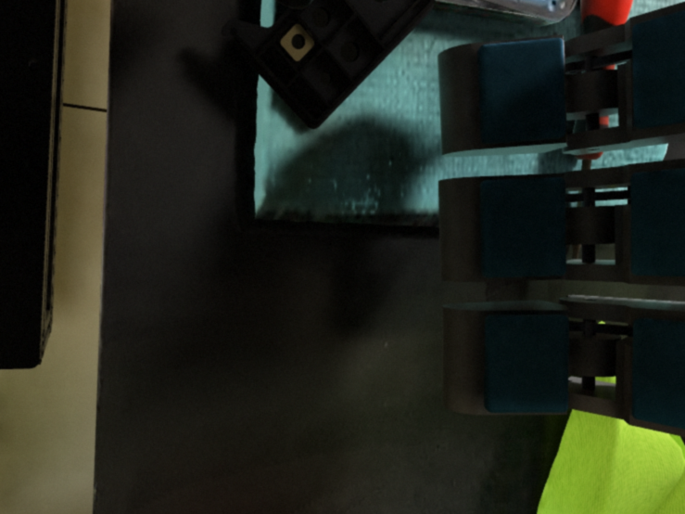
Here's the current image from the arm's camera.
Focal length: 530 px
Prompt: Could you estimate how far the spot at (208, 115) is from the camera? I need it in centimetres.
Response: 12.7 centimetres

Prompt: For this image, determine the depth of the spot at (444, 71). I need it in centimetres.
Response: 12.8 centimetres

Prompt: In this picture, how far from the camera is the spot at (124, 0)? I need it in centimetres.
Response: 11.6 centimetres

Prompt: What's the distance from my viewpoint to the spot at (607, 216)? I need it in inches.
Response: 5.1 inches

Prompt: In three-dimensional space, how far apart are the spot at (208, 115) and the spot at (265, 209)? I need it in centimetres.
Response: 2.7 centimetres

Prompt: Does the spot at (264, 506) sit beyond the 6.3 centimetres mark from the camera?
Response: Yes

